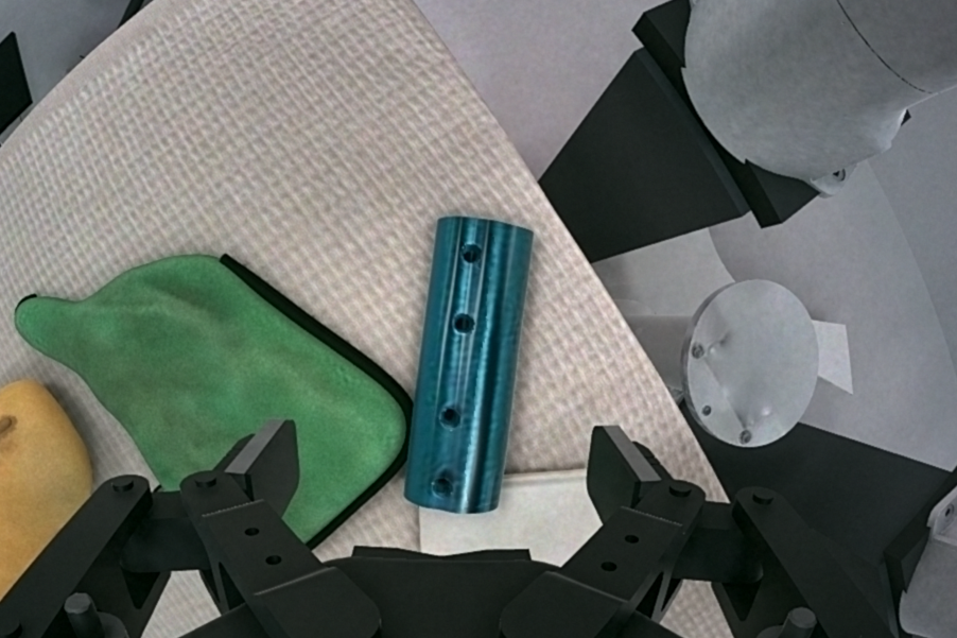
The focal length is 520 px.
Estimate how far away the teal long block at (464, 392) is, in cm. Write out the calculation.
True size ≈ 17.1 cm
Endpoints: (449, 512), (486, 218)
Apparent size = √((486 - 449)² + (512 - 218)²) = 296 px
Depth = focal length · true size / apparent size = 520 · 17.1 / 296 = 30.0 cm
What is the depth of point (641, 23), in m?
0.301
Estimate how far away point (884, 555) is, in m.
0.335
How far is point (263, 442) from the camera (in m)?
0.125
